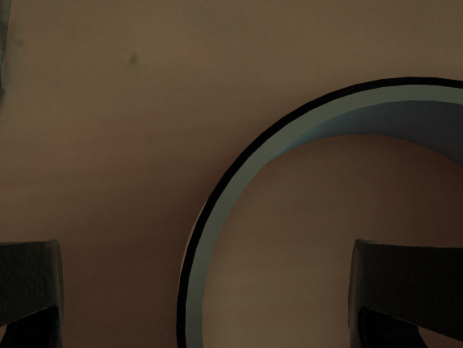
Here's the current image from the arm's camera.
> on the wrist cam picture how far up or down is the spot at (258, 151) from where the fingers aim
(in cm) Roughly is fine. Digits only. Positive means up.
2
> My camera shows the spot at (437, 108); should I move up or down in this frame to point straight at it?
up
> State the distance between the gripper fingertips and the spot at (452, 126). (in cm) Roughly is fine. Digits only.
6
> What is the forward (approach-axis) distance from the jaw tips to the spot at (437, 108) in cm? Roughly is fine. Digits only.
2
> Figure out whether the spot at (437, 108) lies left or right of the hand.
right
